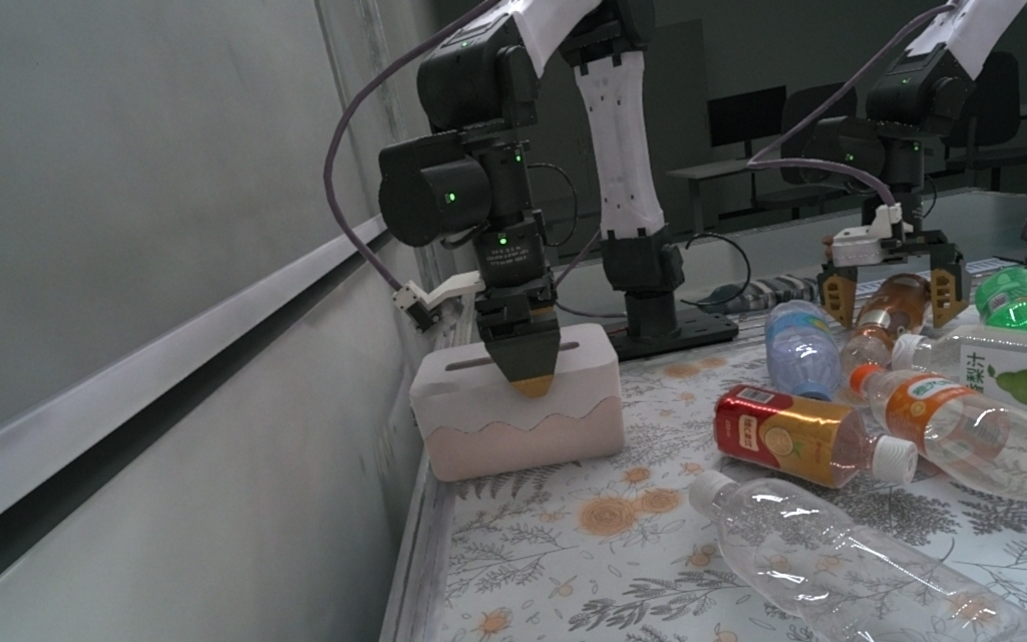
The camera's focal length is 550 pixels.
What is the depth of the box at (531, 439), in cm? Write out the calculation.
Actual size ~ 17.7 cm
Edge pixels: (429, 457), (623, 423)
Size in the image = sqrt((623 - 429)**2 + (457 - 423)**2) = 197 px
Depth = focal length * actual size / size in the image = 550 * 17.7 / 197 = 49.4 cm
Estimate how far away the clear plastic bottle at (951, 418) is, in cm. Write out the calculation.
Actual size ~ 5.9 cm
Edge pixels: (933, 463), (965, 386)
Size in the image = sqrt((965 - 933)**2 + (463 - 386)**2) = 83 px
Depth = focal length * actual size / size in the image = 550 * 5.9 / 83 = 39.1 cm
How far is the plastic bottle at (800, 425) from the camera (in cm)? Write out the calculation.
Actual size ~ 5.9 cm
Edge pixels: (790, 474), (806, 398)
Size in the image = sqrt((806 - 790)**2 + (474 - 398)**2) = 78 px
Depth = focal length * actual size / size in the image = 550 * 5.9 / 78 = 41.6 cm
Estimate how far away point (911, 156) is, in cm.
59.4
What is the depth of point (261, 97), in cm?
55.2
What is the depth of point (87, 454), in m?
0.309
